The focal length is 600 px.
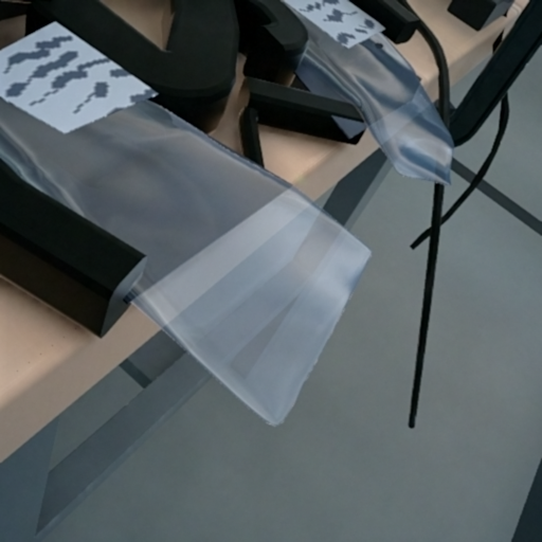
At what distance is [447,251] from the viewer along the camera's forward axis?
5.328 feet

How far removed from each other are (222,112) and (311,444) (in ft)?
3.20

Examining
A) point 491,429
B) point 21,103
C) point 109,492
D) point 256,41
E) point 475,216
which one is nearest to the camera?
point 21,103

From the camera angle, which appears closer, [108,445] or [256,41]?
[256,41]

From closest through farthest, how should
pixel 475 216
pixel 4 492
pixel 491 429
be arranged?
pixel 4 492
pixel 491 429
pixel 475 216

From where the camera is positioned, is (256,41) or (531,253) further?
(531,253)

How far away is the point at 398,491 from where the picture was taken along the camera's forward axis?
43.74 inches

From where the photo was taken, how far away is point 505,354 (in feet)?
4.75

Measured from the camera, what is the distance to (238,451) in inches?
41.34

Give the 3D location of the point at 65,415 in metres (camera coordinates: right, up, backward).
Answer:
(-0.337, -0.236, -0.983)

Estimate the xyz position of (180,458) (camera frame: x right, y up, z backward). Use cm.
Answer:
(-15.1, -31.4, -100.5)

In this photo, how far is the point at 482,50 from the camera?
40.9cm

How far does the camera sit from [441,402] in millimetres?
1283

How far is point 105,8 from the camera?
207 mm

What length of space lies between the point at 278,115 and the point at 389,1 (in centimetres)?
9.5

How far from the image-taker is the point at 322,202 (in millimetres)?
1567

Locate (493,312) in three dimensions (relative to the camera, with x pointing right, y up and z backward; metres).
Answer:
(0.567, -0.106, -1.531)

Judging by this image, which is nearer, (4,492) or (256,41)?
(256,41)

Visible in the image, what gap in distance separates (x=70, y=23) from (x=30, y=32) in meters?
0.02

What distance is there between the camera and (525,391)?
4.572ft

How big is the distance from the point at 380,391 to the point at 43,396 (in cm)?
114.8

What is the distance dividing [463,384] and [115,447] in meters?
0.92

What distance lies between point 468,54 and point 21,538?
1.704ft
